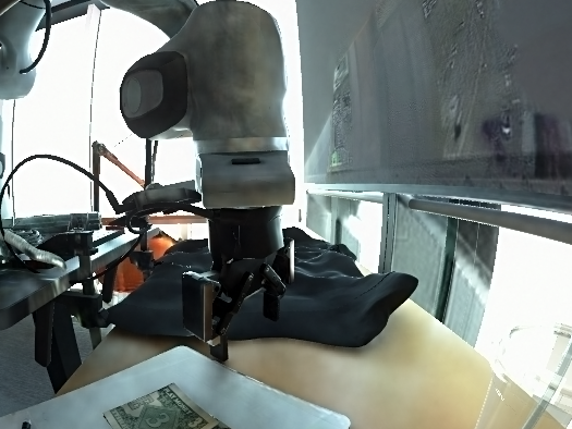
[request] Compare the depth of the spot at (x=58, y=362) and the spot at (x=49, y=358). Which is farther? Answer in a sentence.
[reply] Measured from the camera, the farther of the spot at (x=58, y=362) and the spot at (x=49, y=358) is the spot at (x=58, y=362).
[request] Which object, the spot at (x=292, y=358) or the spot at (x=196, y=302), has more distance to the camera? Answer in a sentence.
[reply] Looking at the spot at (x=292, y=358) and the spot at (x=196, y=302), the one further back is the spot at (x=292, y=358).
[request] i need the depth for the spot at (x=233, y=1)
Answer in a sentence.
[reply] The spot at (x=233, y=1) lies at roughly 19.7 cm from the camera.
